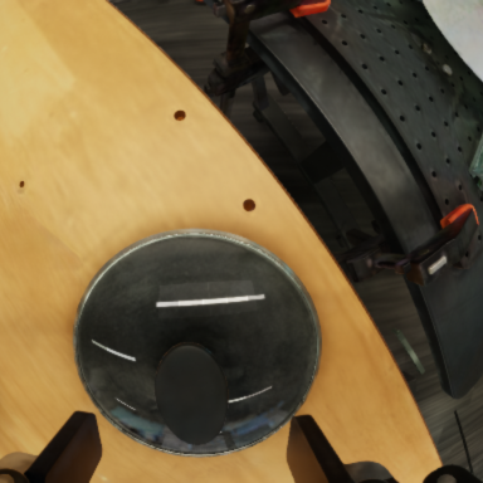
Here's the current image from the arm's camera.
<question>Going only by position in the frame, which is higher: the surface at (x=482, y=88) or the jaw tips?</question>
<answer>the surface at (x=482, y=88)</answer>
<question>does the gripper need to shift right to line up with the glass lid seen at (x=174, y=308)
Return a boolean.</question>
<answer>false</answer>
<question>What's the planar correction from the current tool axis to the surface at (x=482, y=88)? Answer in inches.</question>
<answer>12.0 inches right / 9.2 inches up</answer>
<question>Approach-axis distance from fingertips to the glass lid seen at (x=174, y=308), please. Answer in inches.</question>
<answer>2.7 inches</answer>
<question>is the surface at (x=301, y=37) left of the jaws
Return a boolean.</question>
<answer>false</answer>
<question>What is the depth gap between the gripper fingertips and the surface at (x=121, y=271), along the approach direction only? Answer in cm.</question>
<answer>7.8 centimetres</answer>
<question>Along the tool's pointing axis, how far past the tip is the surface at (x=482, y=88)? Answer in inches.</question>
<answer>3.2 inches</answer>
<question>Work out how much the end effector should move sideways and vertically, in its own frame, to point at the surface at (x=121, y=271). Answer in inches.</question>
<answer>1.9 inches left / 2.0 inches up</answer>
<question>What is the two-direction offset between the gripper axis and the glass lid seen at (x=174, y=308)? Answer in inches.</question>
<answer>0.5 inches left / 1.2 inches up</answer>
